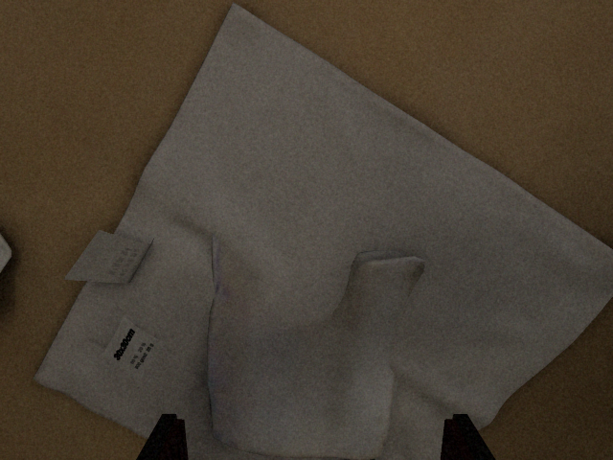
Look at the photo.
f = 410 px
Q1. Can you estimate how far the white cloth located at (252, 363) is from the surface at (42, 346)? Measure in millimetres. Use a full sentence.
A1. The distance separating the surface at (42, 346) and the white cloth located at (252, 363) is roughly 157 mm.

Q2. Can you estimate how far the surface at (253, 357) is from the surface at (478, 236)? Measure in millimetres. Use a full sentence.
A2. The distance separating the surface at (478, 236) and the surface at (253, 357) is roughly 173 mm.

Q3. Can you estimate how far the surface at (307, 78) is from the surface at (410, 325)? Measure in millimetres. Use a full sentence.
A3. The distance separating the surface at (410, 325) and the surface at (307, 78) is roughly 177 mm.

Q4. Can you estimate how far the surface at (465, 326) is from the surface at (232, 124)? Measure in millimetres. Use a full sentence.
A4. The distance separating the surface at (232, 124) and the surface at (465, 326) is roughly 207 mm.

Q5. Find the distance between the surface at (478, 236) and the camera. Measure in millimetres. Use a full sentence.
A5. From the viewpoint of this photo, the surface at (478, 236) is 270 mm away.

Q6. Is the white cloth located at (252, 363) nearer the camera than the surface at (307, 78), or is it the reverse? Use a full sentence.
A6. Of the white cloth located at (252, 363) and the surface at (307, 78), the one in front from the camera's view is the surface at (307, 78).

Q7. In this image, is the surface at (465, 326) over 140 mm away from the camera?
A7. Yes.

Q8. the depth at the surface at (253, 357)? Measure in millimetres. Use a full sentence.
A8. The surface at (253, 357) has a depth from the camera of 285 mm.

